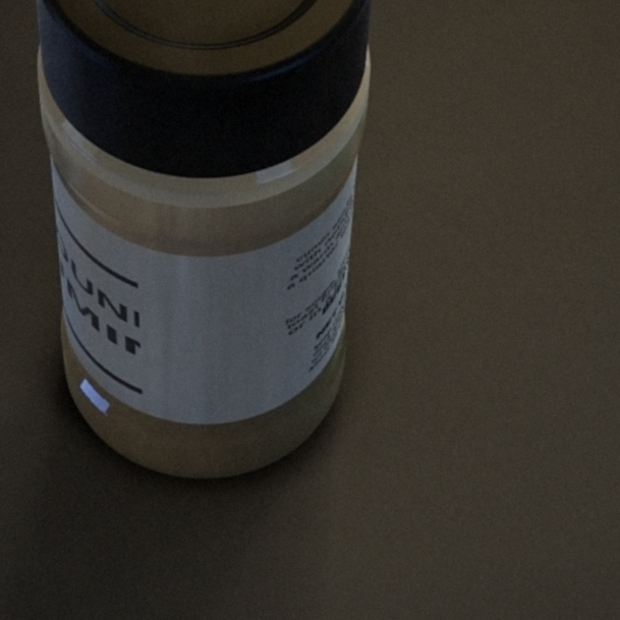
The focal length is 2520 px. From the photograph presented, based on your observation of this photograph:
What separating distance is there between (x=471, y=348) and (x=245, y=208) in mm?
88

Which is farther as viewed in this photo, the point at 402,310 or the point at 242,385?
the point at 402,310

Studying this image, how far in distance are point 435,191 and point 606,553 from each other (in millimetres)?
73

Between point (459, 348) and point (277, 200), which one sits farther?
point (459, 348)

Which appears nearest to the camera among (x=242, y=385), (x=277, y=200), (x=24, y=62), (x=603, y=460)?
(x=277, y=200)

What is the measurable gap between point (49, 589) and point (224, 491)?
0.105 ft

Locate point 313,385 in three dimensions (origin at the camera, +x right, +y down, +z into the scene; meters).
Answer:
(0.000, 0.012, 0.389)

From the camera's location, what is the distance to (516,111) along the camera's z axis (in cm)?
44.0

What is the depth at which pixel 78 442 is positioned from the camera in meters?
0.402

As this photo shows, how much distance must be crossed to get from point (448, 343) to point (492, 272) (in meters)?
0.016

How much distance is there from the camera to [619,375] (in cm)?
41.1

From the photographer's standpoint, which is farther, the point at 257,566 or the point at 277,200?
the point at 257,566

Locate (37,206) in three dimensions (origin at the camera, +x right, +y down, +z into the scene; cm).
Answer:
(-4.6, -1.8, 42.7)

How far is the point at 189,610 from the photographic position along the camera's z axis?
0.386 metres

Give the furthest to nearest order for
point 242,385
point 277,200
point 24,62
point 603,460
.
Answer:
point 24,62
point 603,460
point 242,385
point 277,200

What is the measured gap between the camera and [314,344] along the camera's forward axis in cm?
37.8

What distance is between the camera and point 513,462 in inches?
15.80

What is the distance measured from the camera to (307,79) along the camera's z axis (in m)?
0.319

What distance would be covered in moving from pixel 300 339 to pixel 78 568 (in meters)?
0.052

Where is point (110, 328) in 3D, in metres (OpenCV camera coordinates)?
(-0.029, 0.003, 0.368)

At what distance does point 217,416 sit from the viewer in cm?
38.1

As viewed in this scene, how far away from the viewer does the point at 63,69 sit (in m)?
0.324

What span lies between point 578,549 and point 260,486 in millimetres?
51
